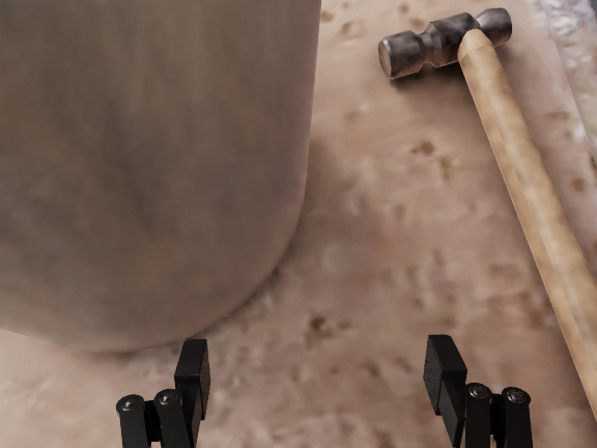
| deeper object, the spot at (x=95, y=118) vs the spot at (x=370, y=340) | the spot at (x=370, y=340) |
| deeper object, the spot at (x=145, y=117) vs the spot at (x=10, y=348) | the spot at (x=10, y=348) |
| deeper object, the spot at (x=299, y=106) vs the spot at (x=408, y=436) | the spot at (x=408, y=436) |
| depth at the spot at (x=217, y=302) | 29.8 centimeters |
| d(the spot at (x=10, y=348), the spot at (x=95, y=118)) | 27.0 centimeters |
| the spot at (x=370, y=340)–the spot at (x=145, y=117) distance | 23.5 centimeters |
